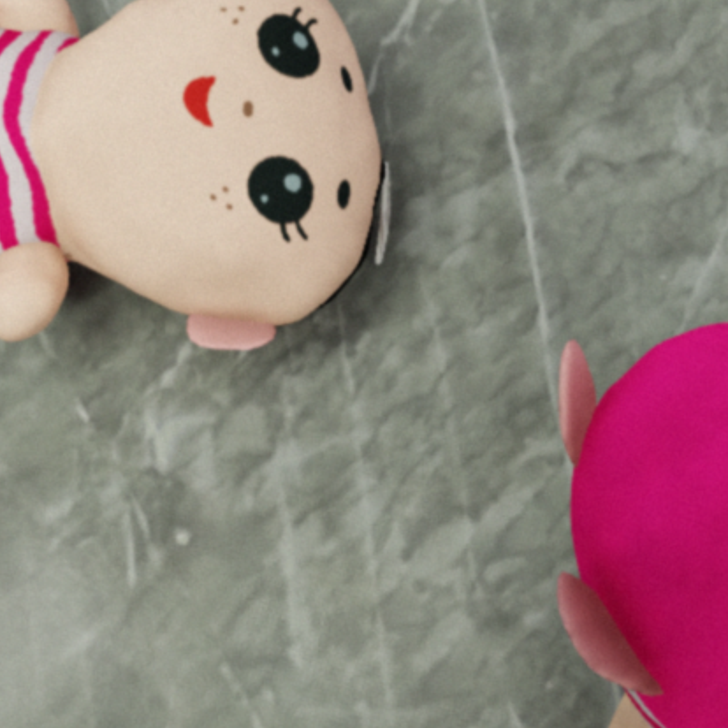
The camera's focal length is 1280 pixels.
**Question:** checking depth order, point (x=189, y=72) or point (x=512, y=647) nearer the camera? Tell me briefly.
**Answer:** The nearer one is point (x=189, y=72).

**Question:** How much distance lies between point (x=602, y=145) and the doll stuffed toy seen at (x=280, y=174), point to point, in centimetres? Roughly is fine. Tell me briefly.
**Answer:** Straight line: 16 centimetres.

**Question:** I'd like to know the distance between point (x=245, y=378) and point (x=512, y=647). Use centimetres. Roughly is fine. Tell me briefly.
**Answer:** Straight line: 13 centimetres.

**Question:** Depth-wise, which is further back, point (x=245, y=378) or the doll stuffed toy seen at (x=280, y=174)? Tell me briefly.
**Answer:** Point (x=245, y=378), by depth.

